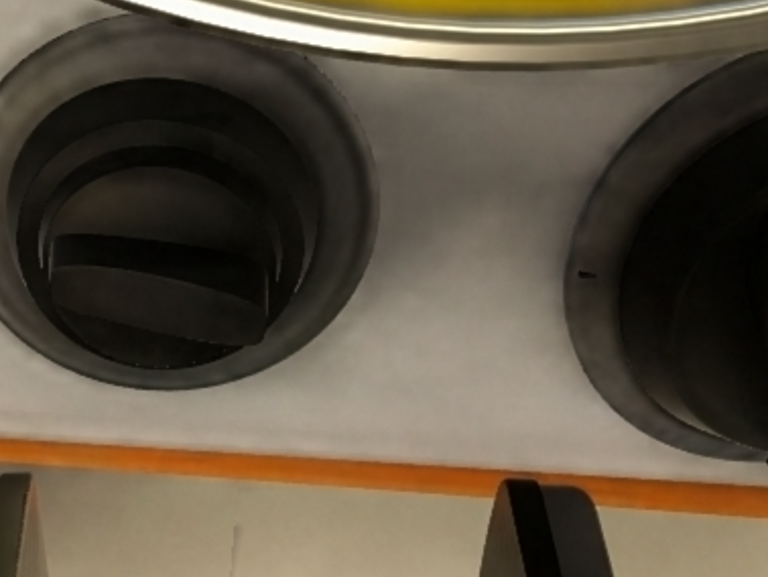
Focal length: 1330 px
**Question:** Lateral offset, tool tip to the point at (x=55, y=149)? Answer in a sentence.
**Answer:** Relative to the jaws, the side-to-side position of the point at (x=55, y=149) is 22 mm to the left.

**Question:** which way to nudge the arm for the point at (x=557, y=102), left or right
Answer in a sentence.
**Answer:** In the photo, the point at (x=557, y=102) is found to the right of the gripper.

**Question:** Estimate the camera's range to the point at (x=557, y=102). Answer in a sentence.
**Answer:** The distance between the lens and the point at (x=557, y=102) is 154 mm.

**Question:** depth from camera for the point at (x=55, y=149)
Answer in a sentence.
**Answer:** The estimated depth of the point at (x=55, y=149) from the camera is 145 mm.

